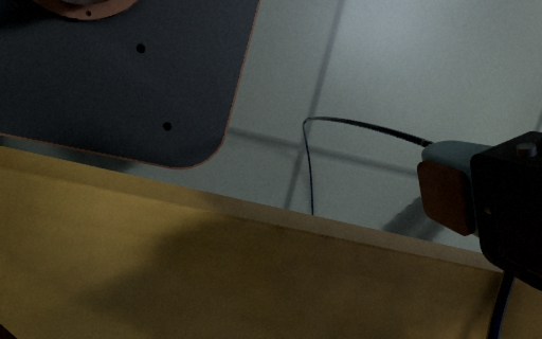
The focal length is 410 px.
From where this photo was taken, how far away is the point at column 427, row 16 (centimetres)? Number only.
91.5
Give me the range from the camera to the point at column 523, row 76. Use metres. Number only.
1.001
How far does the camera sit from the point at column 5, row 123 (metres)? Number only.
0.532
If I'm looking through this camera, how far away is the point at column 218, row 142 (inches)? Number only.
23.4
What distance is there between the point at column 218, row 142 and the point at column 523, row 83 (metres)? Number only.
0.830
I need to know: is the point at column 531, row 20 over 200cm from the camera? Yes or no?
no
